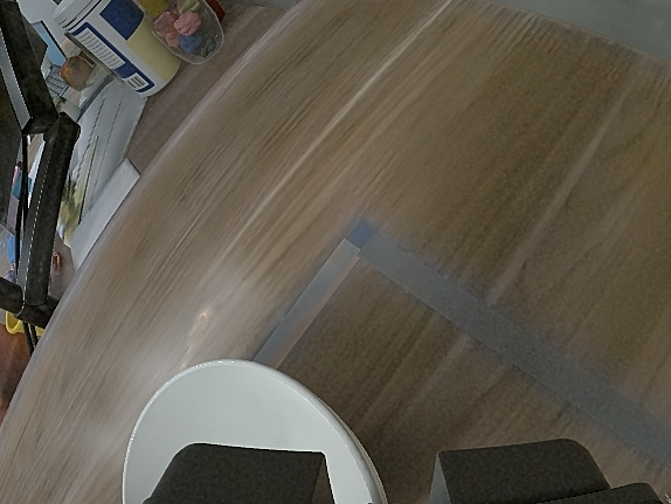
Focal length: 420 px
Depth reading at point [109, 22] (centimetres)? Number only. 49.6
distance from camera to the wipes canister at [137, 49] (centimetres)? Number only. 55.2
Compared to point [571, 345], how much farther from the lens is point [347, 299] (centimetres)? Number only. 6.4
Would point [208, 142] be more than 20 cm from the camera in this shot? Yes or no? yes
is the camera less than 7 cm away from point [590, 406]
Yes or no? no
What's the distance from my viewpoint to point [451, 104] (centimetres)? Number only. 27.0
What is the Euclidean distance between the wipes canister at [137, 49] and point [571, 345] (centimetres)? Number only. 67.0
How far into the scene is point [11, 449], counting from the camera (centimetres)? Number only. 36.6
